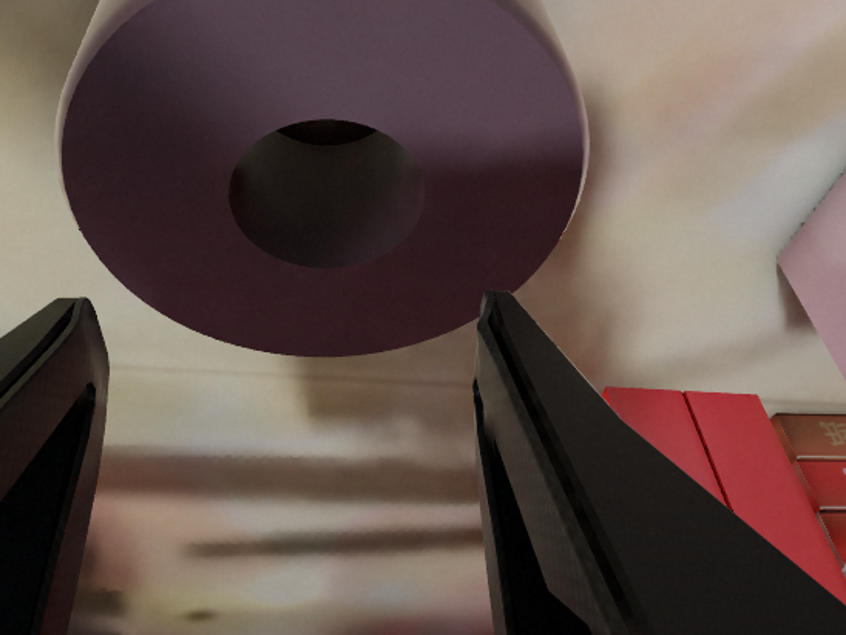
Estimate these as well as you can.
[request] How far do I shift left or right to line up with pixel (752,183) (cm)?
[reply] That's 12.0 cm right.
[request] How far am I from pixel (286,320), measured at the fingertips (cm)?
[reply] It measures 7.7 cm.
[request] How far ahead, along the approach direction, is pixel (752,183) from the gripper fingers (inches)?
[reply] Approximately 4.3 in.
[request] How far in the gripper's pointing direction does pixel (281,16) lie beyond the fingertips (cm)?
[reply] 5.0 cm ahead.
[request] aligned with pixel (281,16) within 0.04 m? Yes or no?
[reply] Yes.
